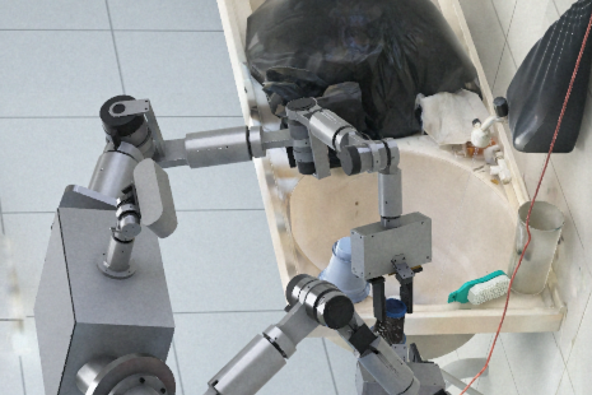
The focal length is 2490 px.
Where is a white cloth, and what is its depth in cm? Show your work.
Position in the image: (452, 128)
Edge pixels: (422, 120), (488, 112)
Span in the image = √((488 − 422)² + (120 − 112)²) = 66 px
Real span ≈ 13.8 cm
Depth = focal length × real span ÷ span in the image = 2490 × 13.8 ÷ 66 = 520.6 cm
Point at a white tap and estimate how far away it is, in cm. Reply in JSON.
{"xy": [481, 131], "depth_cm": 475.4}
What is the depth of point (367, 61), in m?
5.02
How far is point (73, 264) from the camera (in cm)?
417.6
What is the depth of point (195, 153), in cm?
454.0
